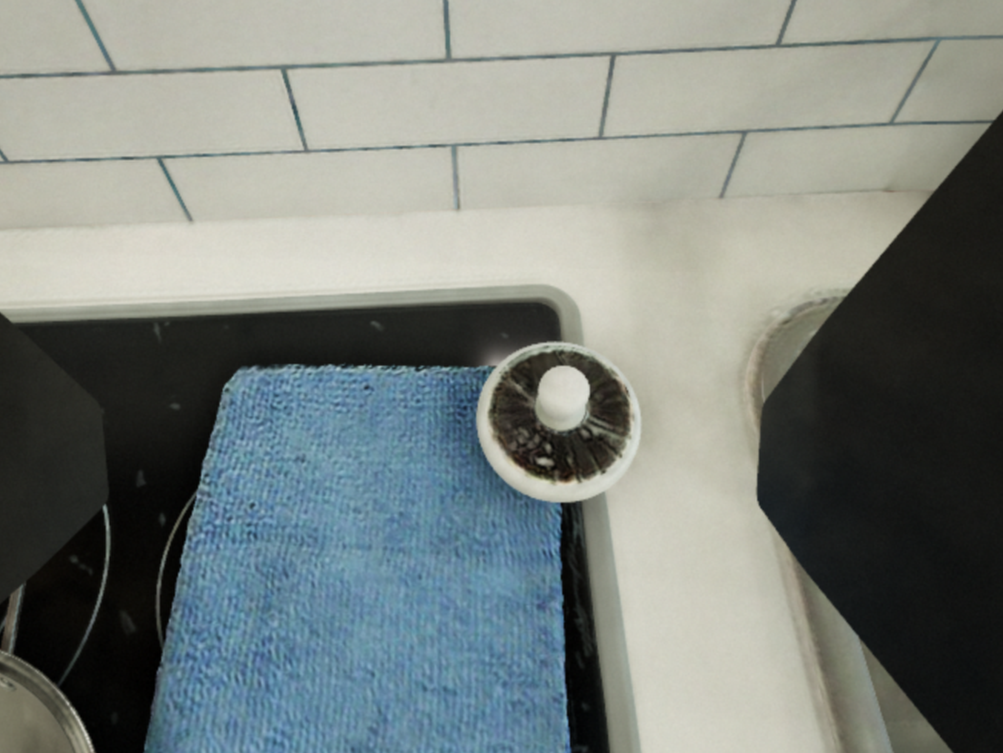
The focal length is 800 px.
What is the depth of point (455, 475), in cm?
23.3
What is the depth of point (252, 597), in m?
0.214
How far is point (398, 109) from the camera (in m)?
0.257
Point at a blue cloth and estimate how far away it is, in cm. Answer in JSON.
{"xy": [410, 618], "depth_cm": 21.2}
